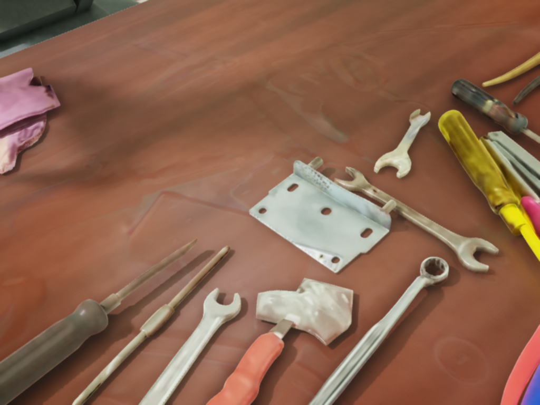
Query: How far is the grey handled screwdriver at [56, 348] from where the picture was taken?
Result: 35.4 centimeters.
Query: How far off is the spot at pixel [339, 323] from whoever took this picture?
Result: 37.3 centimeters.
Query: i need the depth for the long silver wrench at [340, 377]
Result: 34.2 centimeters.
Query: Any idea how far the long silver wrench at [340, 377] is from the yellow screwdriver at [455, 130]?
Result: 22.1 centimeters.
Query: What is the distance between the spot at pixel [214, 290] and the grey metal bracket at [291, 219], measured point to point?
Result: 7.8 centimeters.
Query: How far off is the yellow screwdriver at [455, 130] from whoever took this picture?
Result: 47.6 centimeters.
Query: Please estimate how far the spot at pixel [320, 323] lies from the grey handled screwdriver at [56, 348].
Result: 14.6 centimeters.
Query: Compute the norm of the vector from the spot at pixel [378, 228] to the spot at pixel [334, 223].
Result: 2.9 centimeters.
